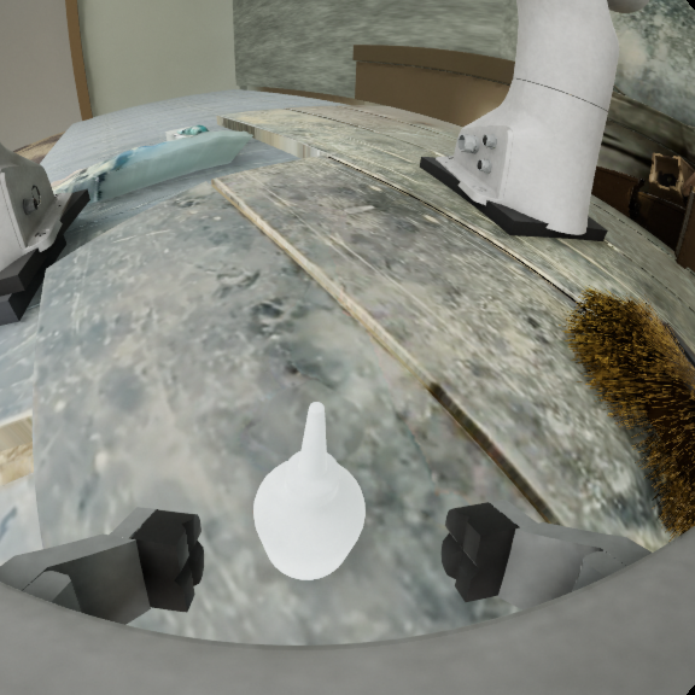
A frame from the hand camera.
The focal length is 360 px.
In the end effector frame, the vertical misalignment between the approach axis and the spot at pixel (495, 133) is twenty-seven centimetres up.
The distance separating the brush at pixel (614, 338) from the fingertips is twenty centimetres.
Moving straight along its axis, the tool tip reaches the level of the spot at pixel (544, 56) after twelve centimetres.
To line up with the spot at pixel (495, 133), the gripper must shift right.
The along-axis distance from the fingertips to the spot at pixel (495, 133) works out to twenty-two centimetres.
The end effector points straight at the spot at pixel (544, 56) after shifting twenty-two centimetres to the right and thirty-one centimetres up.
